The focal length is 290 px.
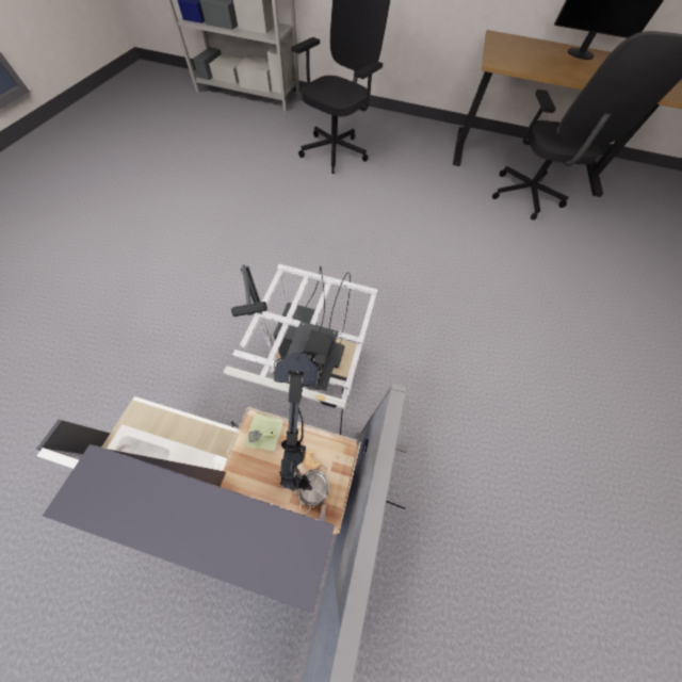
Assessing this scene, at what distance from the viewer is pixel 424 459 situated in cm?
150.4

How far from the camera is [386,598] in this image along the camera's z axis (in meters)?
1.236

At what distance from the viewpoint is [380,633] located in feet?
3.882

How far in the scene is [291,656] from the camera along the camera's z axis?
1.137m

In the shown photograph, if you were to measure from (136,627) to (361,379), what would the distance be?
1.424 meters

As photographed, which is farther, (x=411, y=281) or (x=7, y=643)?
(x=411, y=281)

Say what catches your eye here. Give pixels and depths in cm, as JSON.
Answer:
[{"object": "green cloth", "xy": [263, 422], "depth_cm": 95.9}, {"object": "silver metal pot", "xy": [323, 486], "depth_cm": 88.6}]

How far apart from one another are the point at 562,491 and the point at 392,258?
1.718m

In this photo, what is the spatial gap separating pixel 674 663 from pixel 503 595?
70.5 centimetres

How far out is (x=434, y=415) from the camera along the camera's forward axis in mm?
1616

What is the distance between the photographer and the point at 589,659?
1181 mm

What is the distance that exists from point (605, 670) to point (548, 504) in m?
0.590

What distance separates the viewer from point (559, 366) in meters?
1.803

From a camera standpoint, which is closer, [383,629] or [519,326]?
[383,629]

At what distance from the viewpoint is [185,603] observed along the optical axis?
3.915ft

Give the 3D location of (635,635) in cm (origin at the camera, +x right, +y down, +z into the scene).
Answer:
(125.7, 125.7, 122.3)

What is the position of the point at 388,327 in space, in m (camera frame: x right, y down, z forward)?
(0.309, -0.087, 1.865)

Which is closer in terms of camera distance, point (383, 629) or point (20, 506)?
point (383, 629)
